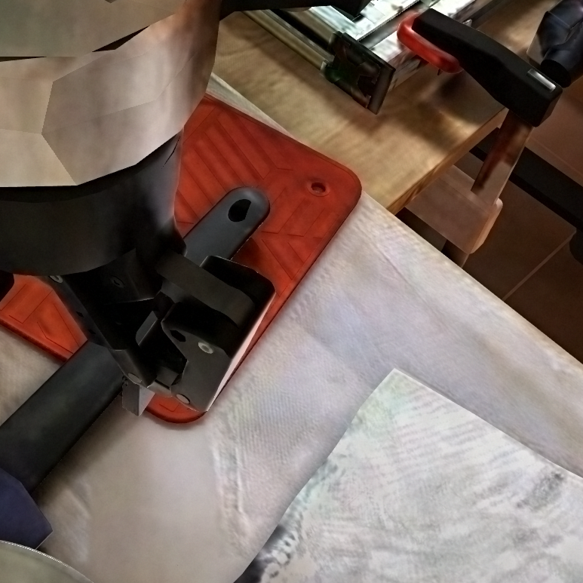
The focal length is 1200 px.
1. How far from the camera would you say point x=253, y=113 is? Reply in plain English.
Close to 66.1 cm.
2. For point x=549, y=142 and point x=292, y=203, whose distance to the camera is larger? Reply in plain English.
Point x=549, y=142 is the farther one.
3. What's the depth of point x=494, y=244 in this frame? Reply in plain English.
Estimated at 190.8 cm.
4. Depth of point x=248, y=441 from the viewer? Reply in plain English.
Looks like 53.5 cm.
